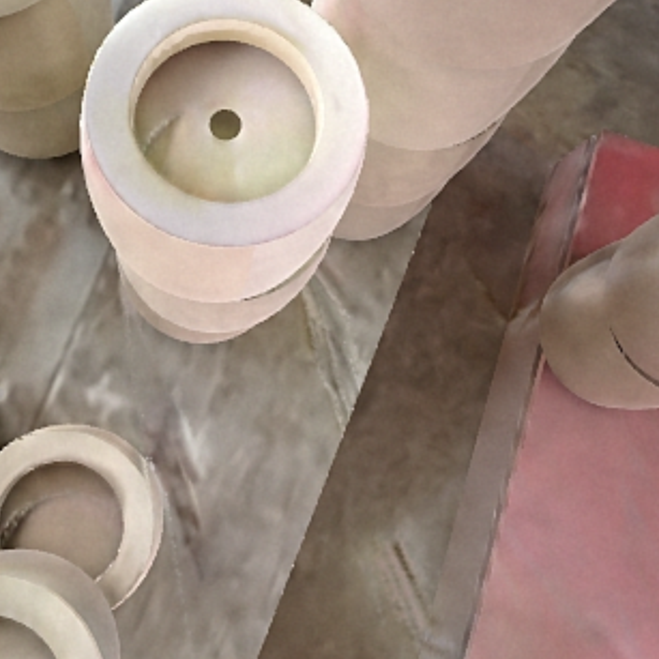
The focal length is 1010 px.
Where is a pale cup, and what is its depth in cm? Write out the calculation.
Pixel: (174, 181)
Edge pixels: (81, 117), (362, 164)
Size in pixels = √((362 − 81)² + (164 − 117)²) = 285 px
True size ≈ 12.4 cm
Distance from the camera = focal length × true size ÷ size in pixels = 1010 × 12.4 ÷ 285 = 43.9 cm
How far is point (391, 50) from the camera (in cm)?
47.3
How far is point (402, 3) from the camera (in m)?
0.417
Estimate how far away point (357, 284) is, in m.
0.835
